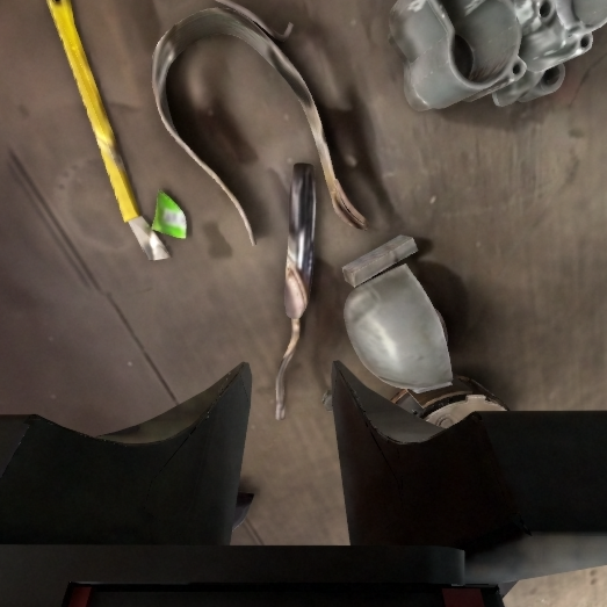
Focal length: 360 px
Compute the depth of the curved strap at (178, 40) in camera coordinates. Give it in centimeters.
Answer: 20.9 centimeters.
Compute the depth of the yellow utility knife at (98, 121) in camera coordinates. Give it in centimeters.
Answer: 22.0 centimeters.
Compute the depth of the spot at (525, 602) in camera coordinates. Give it in centimeters.
Answer: 40.8 centimeters.
Compute the depth of the grey rounded cover at (383, 339) in camera coordinates. Give it in centimeters.
Answer: 23.2 centimeters.
Compute the depth of the spot at (503, 431) in camera coordinates. Give it in centimeters.
Answer: 3.0 centimeters.
Compute the depth of the spot at (200, 390) in camera coordinates. Give it in centimeters.
Answer: 27.1 centimeters.
Measured from the camera, is the spot at (416, 16) farther than the spot at (380, 146)? Yes or no?
Answer: No.
What's the depth of the spot at (348, 239) in this frame (centimeters)?
Answer: 26.4 centimeters.
